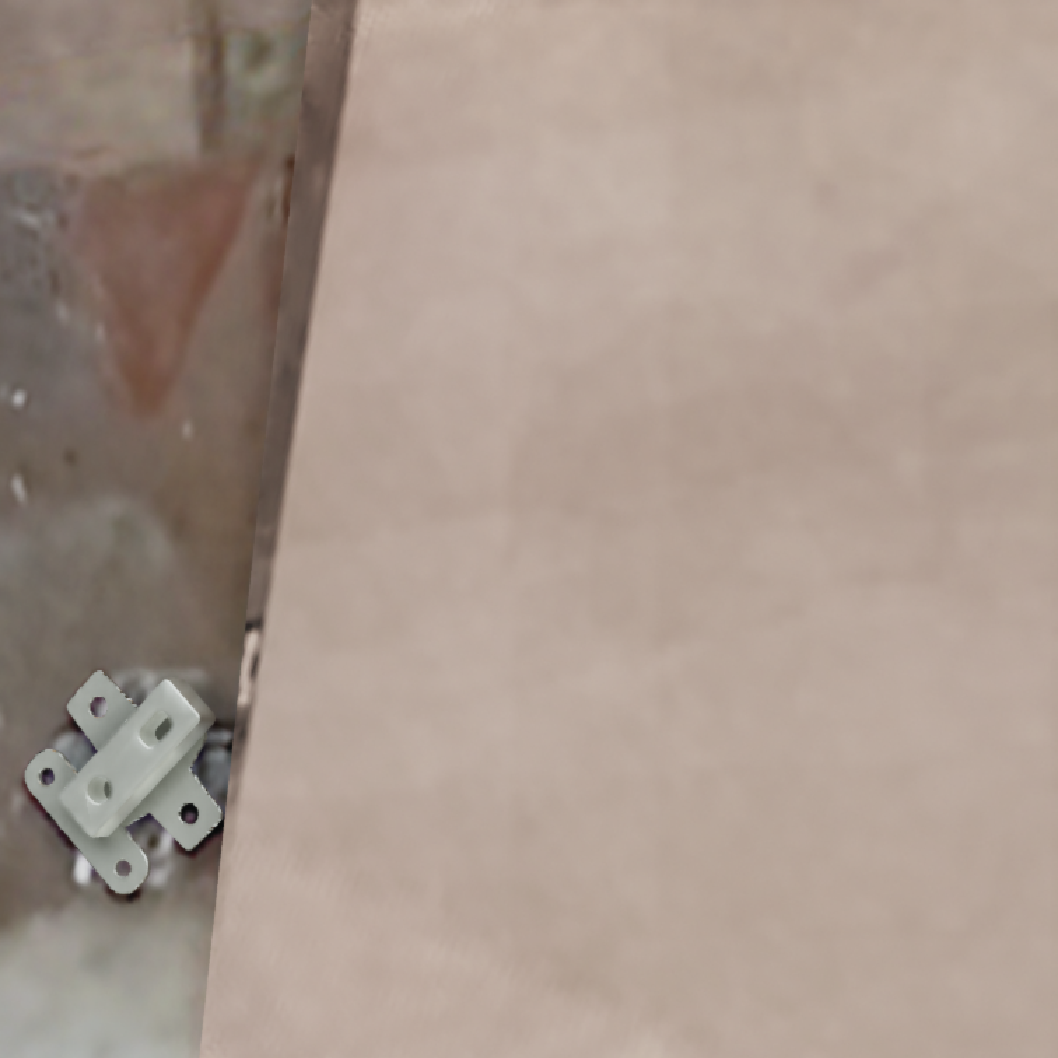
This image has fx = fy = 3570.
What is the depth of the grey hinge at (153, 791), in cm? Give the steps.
Real size: about 5.8 cm
Endpoints: (74, 695), (198, 844)
Size in pixels = sqrt((198 - 74)^2 + (844 - 695)^2) = 194 px
Depth = focal length * real size / size in pixels = 3570 * 5.8 / 194 = 106.7 cm
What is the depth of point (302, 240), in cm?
96.5
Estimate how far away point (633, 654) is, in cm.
90.8
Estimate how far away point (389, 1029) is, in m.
0.934
